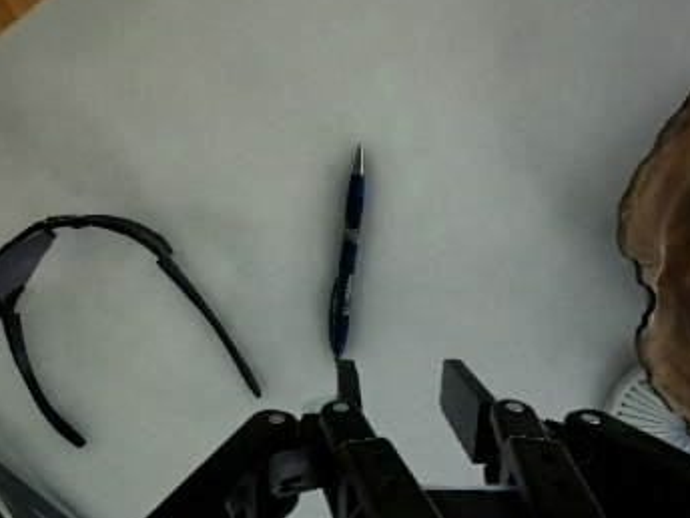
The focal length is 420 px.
Query: Please tell me the depth of pixel (119, 103) as seen from the camera.
A. 8 cm B. 12 cm C. 28 cm D. 18 cm
Result: C
Query: How far from the blue pen @ (335, 324) is the black sunglasses @ (7, 286)?
A. 23 cm B. 37 cm
Result: A
Query: Depth to the blue pen @ (335, 324), please.
A. 20 cm B. 28 cm C. 14 cm D. 10 cm
Result: B
